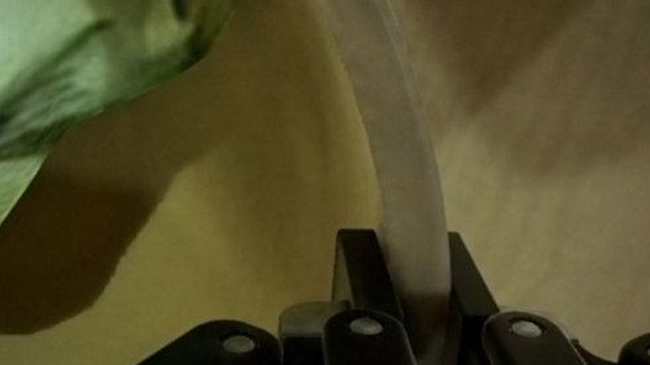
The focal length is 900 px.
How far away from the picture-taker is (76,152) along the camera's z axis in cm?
27.2

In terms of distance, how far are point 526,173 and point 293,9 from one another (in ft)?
0.406

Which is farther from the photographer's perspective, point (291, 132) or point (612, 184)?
point (612, 184)

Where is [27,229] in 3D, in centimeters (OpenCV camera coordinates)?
(-9.5, 1.5, 28.3)

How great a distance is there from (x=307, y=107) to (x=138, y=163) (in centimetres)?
8.0

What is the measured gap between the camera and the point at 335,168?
8.16 inches

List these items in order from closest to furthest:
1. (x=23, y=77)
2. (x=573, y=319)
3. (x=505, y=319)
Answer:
(x=505, y=319)
(x=23, y=77)
(x=573, y=319)

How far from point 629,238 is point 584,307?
29 millimetres

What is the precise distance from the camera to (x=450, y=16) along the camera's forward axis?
0.272 meters

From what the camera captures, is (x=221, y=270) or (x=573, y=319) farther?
(x=573, y=319)

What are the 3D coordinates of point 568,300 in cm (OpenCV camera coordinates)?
(8.3, 4.0, 30.8)

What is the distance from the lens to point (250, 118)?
0.780ft

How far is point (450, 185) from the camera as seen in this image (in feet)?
0.962

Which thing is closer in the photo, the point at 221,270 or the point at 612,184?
the point at 221,270

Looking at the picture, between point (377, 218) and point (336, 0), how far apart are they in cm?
5.8

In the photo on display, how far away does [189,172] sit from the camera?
0.858ft

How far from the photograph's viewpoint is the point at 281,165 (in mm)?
233

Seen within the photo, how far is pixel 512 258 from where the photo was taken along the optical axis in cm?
30.3

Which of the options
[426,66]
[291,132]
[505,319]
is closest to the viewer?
[505,319]

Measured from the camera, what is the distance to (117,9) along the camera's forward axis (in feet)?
0.597

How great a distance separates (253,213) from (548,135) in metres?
0.101

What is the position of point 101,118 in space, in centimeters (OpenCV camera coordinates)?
(-6.7, -1.9, 26.8)

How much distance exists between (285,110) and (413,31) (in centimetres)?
6.9
